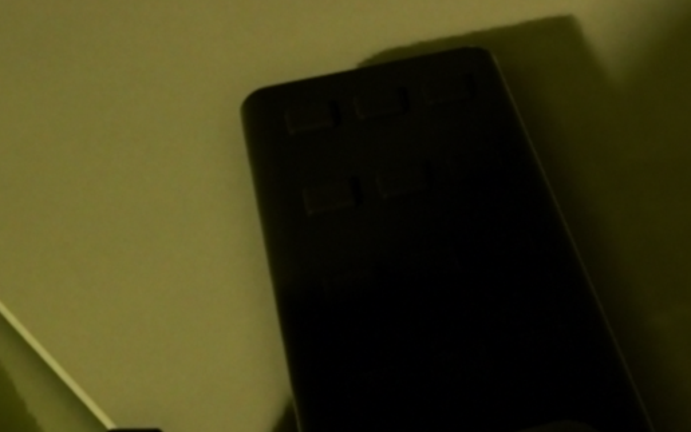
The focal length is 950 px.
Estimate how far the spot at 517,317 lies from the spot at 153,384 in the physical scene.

about 6.5 cm

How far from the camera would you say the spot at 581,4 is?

about 21.3 cm

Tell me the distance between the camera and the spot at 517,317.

about 14.2 cm

